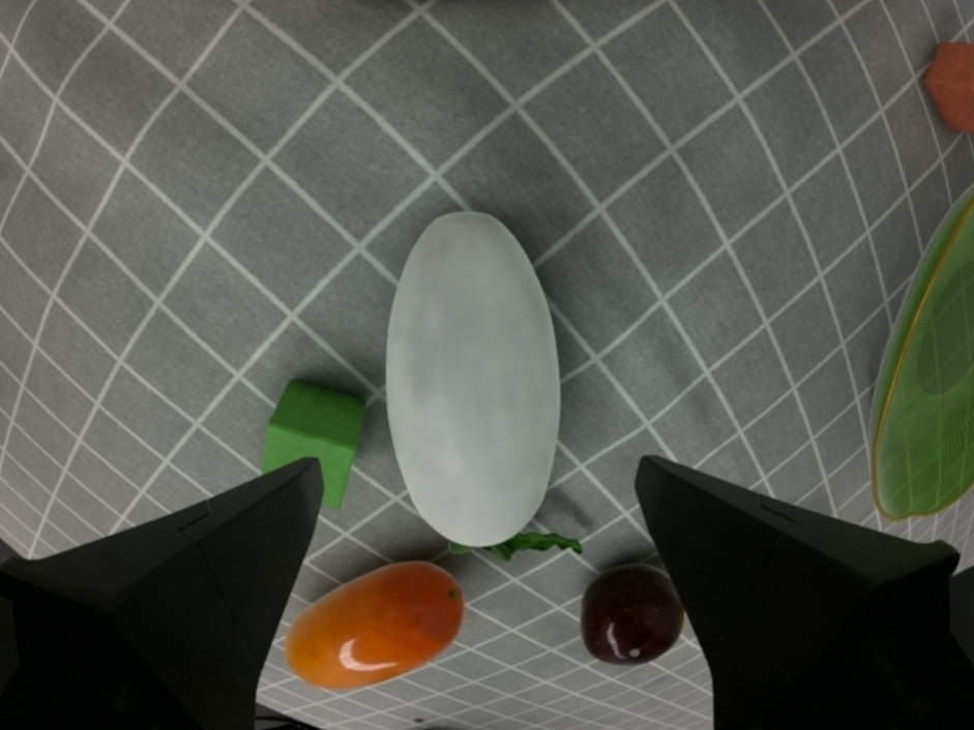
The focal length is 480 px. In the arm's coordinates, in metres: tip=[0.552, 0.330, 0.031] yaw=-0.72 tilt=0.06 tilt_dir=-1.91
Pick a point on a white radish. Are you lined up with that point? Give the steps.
White radish: at (478, 286)
Going straight down, the gripper lands at: (476, 419)
Offset right in the image ≈ 0.000 m
Offset up in the image ≈ 0.036 m
Image right, in the arm's axes = (cos(yaw), sin(yaw)) = (cos(-0.72), sin(-0.72)) = (0.752, -0.659)
Image up, in the arm's axes = (-sin(yaw), cos(yaw)) = (0.659, 0.752)
Move = offset right × image right + offset up × image up = 0.000 × (0.752, -0.659) + 0.036 × (0.659, 0.752) = (0.024, 0.027) m
Target = tip + move = (0.552, 0.330) + (0.024, 0.027) = (0.576, 0.357) m
Length of the move = √(0.024² + 0.027²) = 0.036 m
Lined up (within 0.02 m)? 0.036 ≥ 0.02, so no
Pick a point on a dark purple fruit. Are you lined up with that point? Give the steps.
Dark purple fruit: at (639, 620)
Going straight down, the gripper lands at: (476, 419)
Offset right in the image ≈ 0.091 m
Offset up in the image ≈ -0.140 m
Image right, in the arm's axes = (cos(yaw), sin(yaw)) = (cos(-0.72), sin(-0.72)) = (0.752, -0.659)
Image up, in the arm's axes = (-sin(yaw), cos(yaw)) = (0.659, 0.752)
Move = offset right × image right + offset up × image up = 0.091 × (0.752, -0.659) + (-0.140) × (0.659, 0.752) = (-0.024, -0.165) m
Target = tip + move = (0.552, 0.330) + (-0.024, -0.165) = (0.528, 0.165) m
Length of the move = √((-0.024)² + (-0.165)²) = 0.167 m
Lined up (within 0.02 m)? 0.167 ≥ 0.02, so no
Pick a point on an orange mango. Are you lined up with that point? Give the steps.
Orange mango: at (367, 646)
Going straight down, the gripper lands at: (476, 419)
Offset right in the image ≈ -0.048 m
Offset up in the image ≈ -0.132 m
Image right, in the arm's axes = (cos(yaw), sin(yaw)) = (cos(-0.72), sin(-0.72)) = (0.752, -0.659)
Image up, in the arm's axes = (-sin(yaw), cos(yaw)) = (0.659, 0.752)
Move = offset right × image right + offset up × image up = -0.048 × (0.752, -0.659) + (-0.132) × (0.659, 0.752) = (-0.123, -0.068) m
Target = tip + move = (0.552, 0.330) + (-0.123, -0.068) = (0.429, 0.262) m
Length of the move = √((-0.123)² + (-0.068)²) = 0.141 m
Lined up (within 0.02 m)? 0.141 ≥ 0.02, so no
